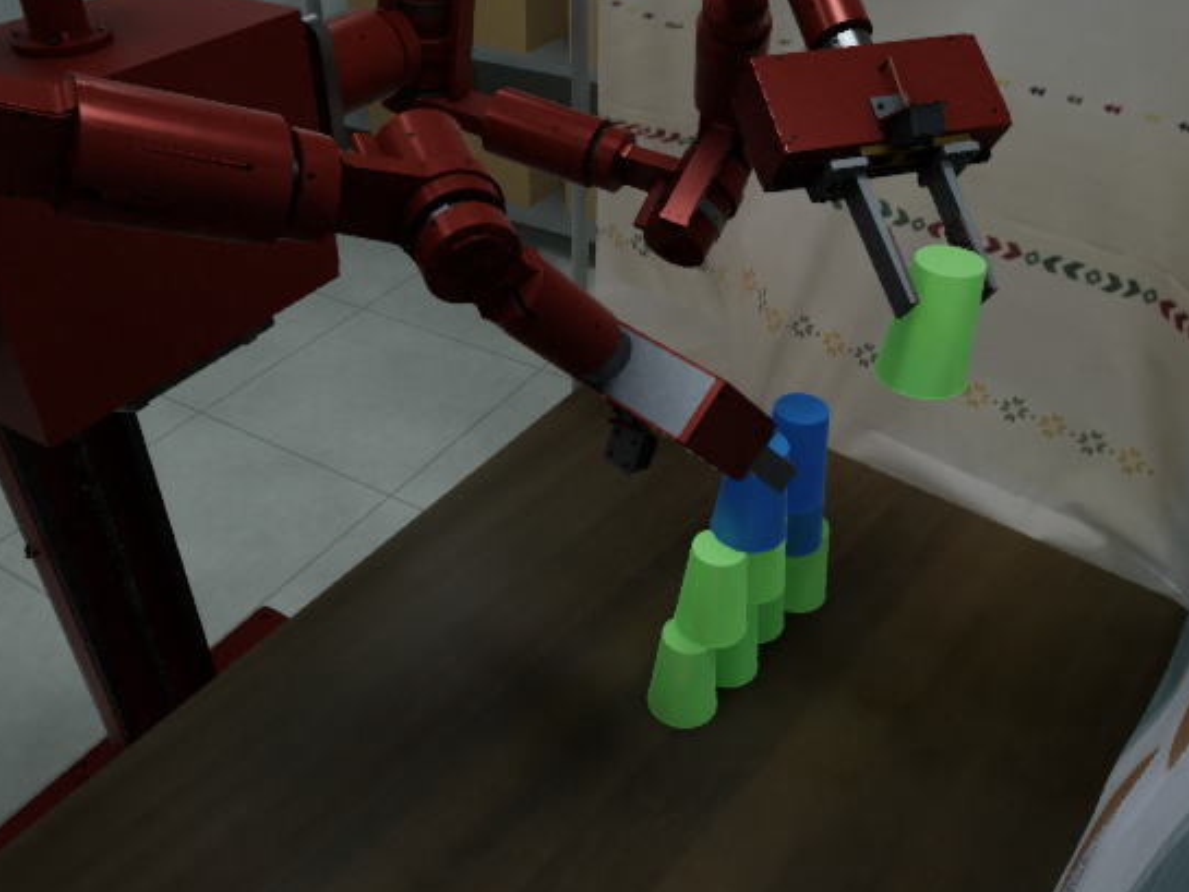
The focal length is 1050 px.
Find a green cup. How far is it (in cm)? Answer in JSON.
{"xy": [923, 371], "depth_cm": 66.3}
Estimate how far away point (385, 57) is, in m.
0.95
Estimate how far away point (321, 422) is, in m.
2.53
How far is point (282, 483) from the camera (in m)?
2.35
